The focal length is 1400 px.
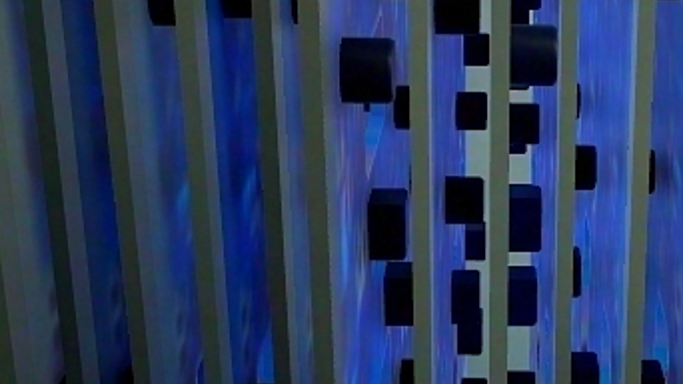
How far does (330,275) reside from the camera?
0.370 ft

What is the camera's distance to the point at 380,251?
0.145 m

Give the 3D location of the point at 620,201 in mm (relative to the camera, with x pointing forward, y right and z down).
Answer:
(149, 30, 1)

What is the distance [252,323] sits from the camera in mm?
156

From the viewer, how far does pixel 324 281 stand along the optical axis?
11.3cm

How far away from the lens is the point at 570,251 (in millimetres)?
140

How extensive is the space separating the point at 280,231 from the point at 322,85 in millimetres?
28

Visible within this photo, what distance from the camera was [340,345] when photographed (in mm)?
120

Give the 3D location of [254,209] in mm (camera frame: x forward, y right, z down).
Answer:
(157, -10, 2)

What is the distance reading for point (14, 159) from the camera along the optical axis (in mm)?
141

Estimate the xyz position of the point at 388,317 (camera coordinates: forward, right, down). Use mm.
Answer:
(165, 6, 15)

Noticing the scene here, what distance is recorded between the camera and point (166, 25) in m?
0.140

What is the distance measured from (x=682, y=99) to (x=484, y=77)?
337mm

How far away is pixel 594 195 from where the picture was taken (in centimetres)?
19.0
